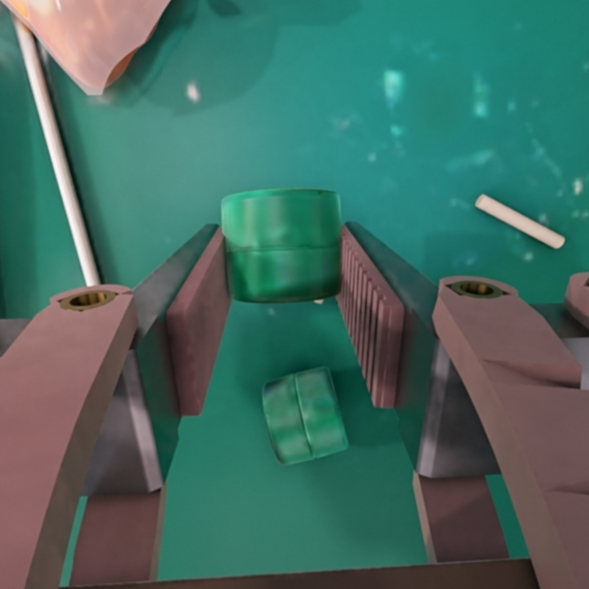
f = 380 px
| the surface at 579,531–the surface at 167,529 distance | 194 mm |
| greater camera distance (the long white stick @ 57,161, the surface at 167,529) | the surface at 167,529 |
| foreground pick, the green cylinder @ 303,243 vs the surface at 388,287 | the surface at 388,287 |
| the surface at 579,531 or the surface at 460,529 in front | the surface at 579,531 |
| the surface at 375,65 depth value | 145 mm |
| camera depth of the surface at 344,114 | 148 mm |
